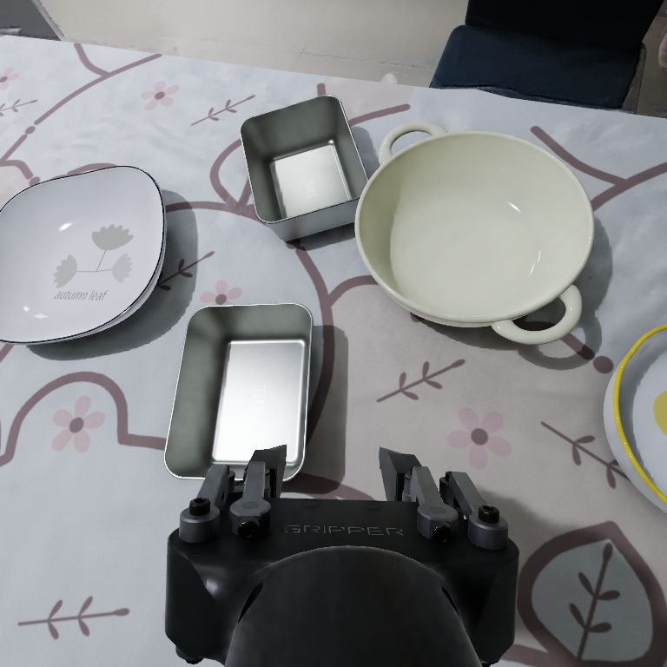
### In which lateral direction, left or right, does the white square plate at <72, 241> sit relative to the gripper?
left

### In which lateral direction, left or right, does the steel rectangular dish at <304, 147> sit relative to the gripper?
left

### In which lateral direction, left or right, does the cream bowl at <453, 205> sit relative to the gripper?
right

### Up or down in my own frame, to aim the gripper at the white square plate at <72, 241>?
up

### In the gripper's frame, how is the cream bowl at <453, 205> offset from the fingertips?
11.5 cm to the right, 17.5 cm up, 15.4 cm forward

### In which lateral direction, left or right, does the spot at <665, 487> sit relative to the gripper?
right

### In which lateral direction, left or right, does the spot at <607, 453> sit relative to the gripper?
right

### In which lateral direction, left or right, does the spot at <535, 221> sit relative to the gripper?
right

